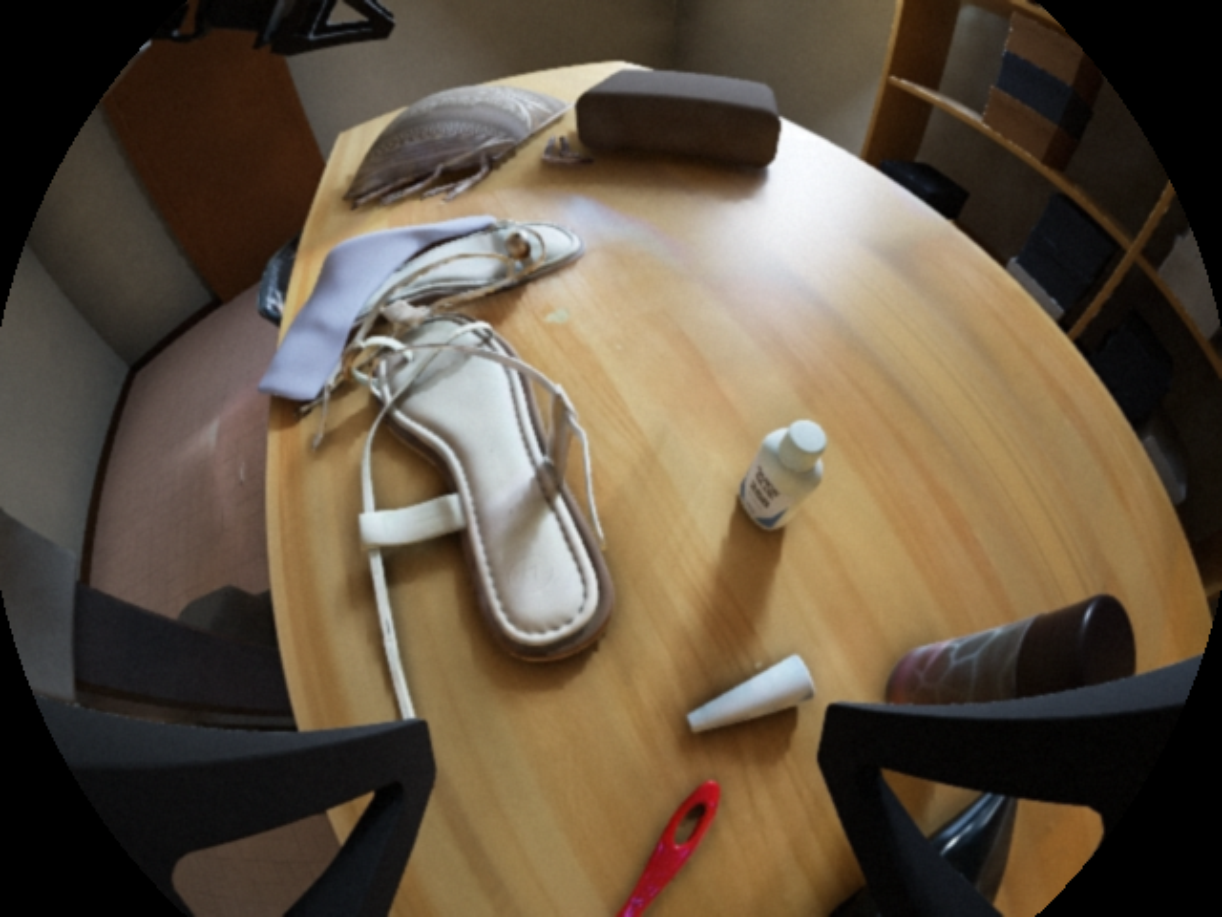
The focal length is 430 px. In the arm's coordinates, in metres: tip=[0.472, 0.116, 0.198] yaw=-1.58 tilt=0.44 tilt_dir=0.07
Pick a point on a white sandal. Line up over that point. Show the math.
White sandal: at (474, 392)
Spot straight below the gripper: (627, 709)
Error right in the image ~ -0.090 m
Error up in the image ~ 0.170 m
Image right, in the arm's axes = (cos(yaw), sin(yaw)) = (cos(-1.58), sin(-1.58)) = (-0.009, -1.000)
Image up, in the arm's axes = (-sin(yaw), cos(yaw)) = (1.000, -0.009)
Move = error right * image right + error up * image up = -0.090 * (-0.009, -1.000) + 0.170 * (1.000, -0.009) = (0.171, 0.088) m
Target = tip + move = (0.472, 0.116) + (0.171, 0.088) = (0.643, 0.204) m
Length of the move = sqrt(0.171**2 + 0.088**2) = 0.192 m
Lined up before moving (within 0.02 m)? 0.192 >= 0.02, so no
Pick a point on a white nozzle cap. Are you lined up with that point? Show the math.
White nozzle cap: at (795, 684)
Spot straight below the gripper: (627, 709)
Error right in the image ~ 0.072 m
Error up in the image ~ 0.007 m
Image right, in the arm's axes = (cos(yaw), sin(yaw)) = (cos(-1.58), sin(-1.58)) = (-0.009, -1.000)
Image up, in the arm's axes = (-sin(yaw), cos(yaw)) = (1.000, -0.009)
Move = error right * image right + error up * image up = 0.072 * (-0.009, -1.000) + 0.007 * (1.000, -0.009) = (0.006, -0.072) m
Target = tip + move = (0.472, 0.116) + (0.006, -0.072) = (0.478, 0.044) m
Length of the move = sqrt(0.006**2 + (-0.072)**2) = 0.072 m
Lined up (within 0.02 m)? 0.072 >= 0.02, so no
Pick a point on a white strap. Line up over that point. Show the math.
White strap: at (377, 579)
Spot straight below the gripper: (627, 709)
Error right in the image ~ -0.128 m
Error up in the image ~ 0.055 m
Image right, in the arm's axes = (cos(yaw), sin(yaw)) = (cos(-1.58), sin(-1.58)) = (-0.009, -1.000)
Image up, in the arm's axes = (-sin(yaw), cos(yaw)) = (1.000, -0.009)
Move = error right * image right + error up * image up = -0.128 * (-0.009, -1.000) + 0.055 * (1.000, -0.009) = (0.056, 0.128) m
Target = tip + move = (0.472, 0.116) + (0.056, 0.128) = (0.528, 0.244) m
Length of the move = sqrt(0.056**2 + 0.128**2) = 0.140 m
Lined up before moving (within 0.02 m)? 0.140 >= 0.02, so no
